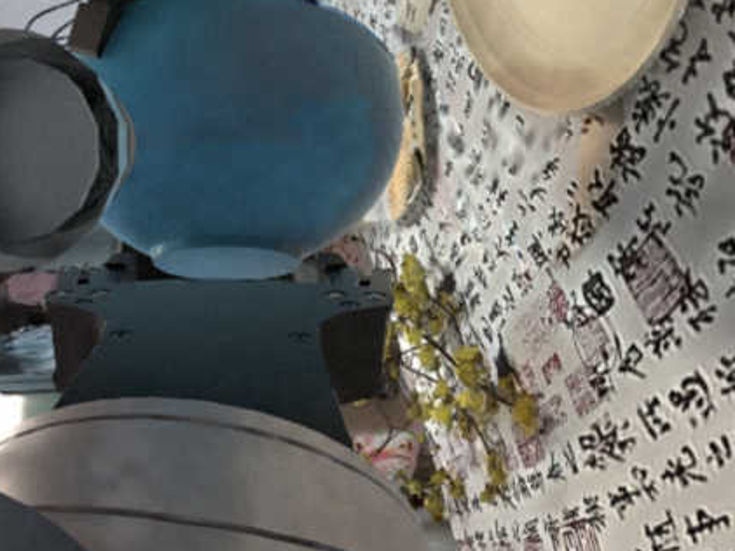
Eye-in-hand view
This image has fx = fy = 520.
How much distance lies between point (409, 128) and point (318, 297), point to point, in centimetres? about 32.1 cm
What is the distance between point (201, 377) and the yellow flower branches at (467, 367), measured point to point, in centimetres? about 28.9 cm
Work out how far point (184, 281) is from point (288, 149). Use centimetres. about 5.1 cm
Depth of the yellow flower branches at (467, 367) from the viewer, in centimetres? about 35.1 cm
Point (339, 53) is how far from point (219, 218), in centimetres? about 6.7 cm
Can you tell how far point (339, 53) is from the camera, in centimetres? about 15.5 cm
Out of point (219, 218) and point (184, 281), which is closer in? point (184, 281)
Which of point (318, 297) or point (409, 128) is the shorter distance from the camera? point (318, 297)
